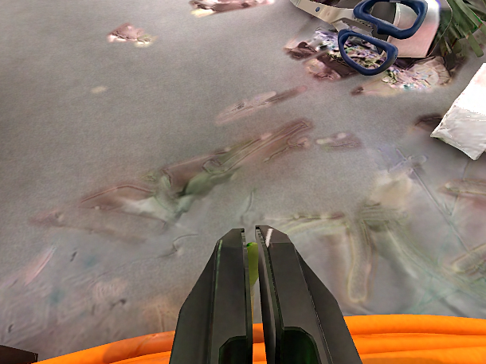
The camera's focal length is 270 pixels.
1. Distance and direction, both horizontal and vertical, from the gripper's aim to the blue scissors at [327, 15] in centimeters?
10.3 cm right and 11.6 cm up
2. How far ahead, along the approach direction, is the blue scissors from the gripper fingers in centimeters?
26.8 cm
